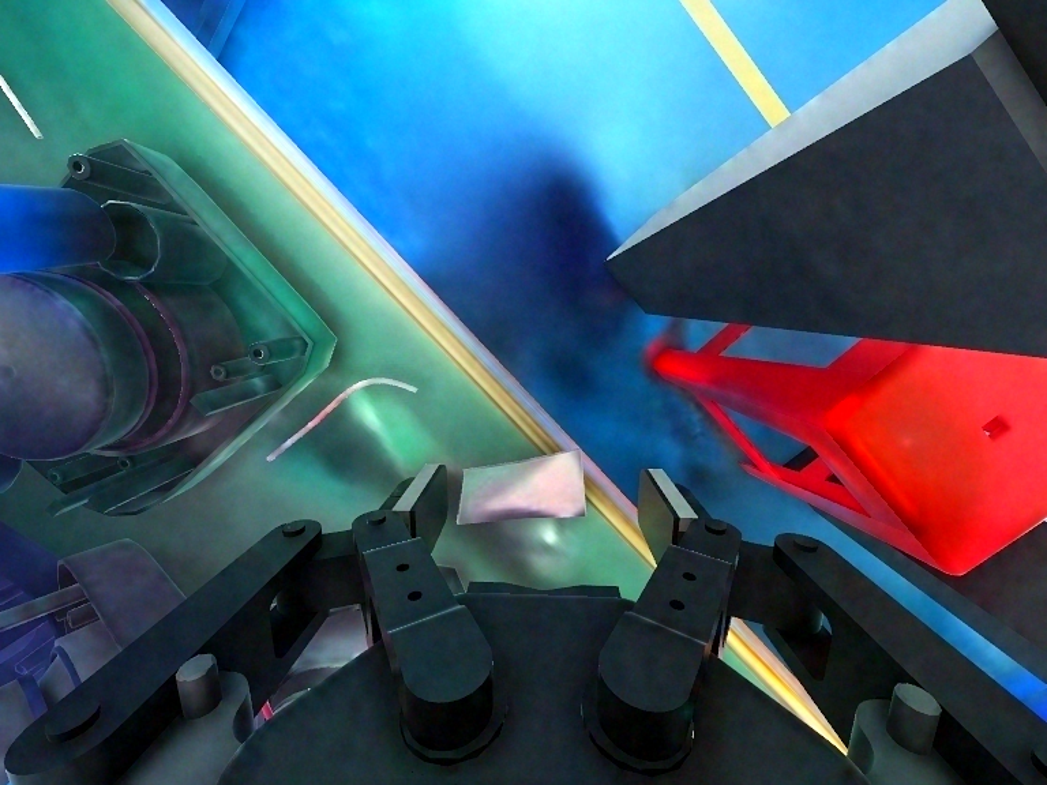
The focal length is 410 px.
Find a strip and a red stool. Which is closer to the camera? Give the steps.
Strip: at (539, 498), depth ≈ 15.1 cm
Red stool: at (874, 410), depth ≈ 44.4 cm
Compare the depths: 15.1 < 44.4
Closer: strip
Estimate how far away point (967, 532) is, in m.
0.471
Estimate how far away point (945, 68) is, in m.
0.140
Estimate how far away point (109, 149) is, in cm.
12.5
